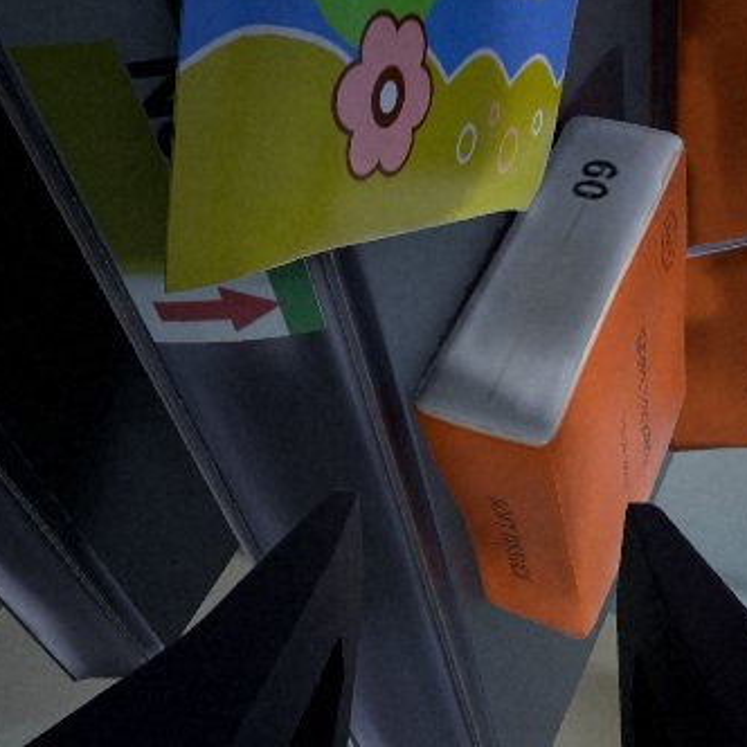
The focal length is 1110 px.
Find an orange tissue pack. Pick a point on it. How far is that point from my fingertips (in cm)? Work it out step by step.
Where the fingertips would meet: pixel (490, 541), depth ≈ 11.5 cm
Orange tissue pack: pixel (552, 406), depth ≈ 21.8 cm
Ahead = object depth - fingertip depth = 21.8 - 11.5 = 10.3 cm
Right of the fingertips ≈ 1.9 cm
Down from the fingertips ≈ -0.6 cm
Total distance = √(ahead² + right² + down²) = √(10.3² + 1.9² + (-0.6)²) = 10.5 cm
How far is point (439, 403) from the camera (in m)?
0.224
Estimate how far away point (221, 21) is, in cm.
13.5
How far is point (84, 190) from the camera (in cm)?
17.1
